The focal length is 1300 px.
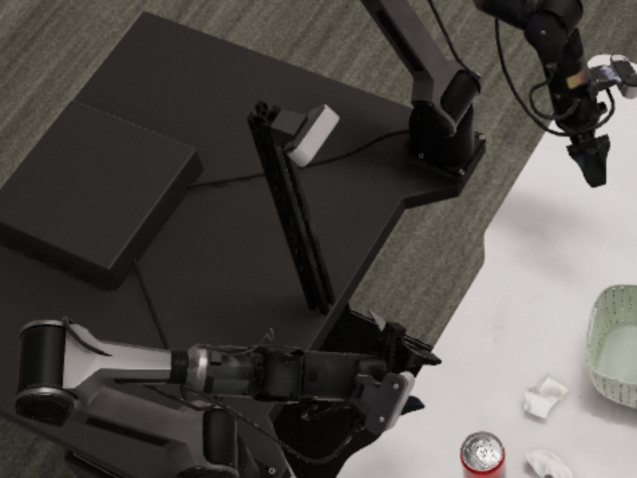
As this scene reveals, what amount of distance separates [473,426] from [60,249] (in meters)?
0.662

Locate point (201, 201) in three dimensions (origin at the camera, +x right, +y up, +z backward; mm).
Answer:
(-179, 57, -2030)

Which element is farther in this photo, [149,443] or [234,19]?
[234,19]

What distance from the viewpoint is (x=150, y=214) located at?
6.452 feet

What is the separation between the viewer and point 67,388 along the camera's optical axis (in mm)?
1411

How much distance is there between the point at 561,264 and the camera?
1.894 m

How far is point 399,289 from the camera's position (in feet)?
9.141

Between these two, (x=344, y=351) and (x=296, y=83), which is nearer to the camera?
(x=296, y=83)

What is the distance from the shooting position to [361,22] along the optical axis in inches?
126.57

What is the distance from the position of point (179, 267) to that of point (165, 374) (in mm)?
535

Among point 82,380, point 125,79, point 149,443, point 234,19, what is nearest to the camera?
point 82,380

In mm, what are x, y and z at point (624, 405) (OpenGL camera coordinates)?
(420, -228, -1758)

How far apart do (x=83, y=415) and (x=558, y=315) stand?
70.5cm

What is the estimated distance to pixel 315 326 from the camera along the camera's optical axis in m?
1.879

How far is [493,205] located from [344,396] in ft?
4.623

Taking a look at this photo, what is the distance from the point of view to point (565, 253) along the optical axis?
1.902 m

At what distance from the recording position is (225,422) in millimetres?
1645
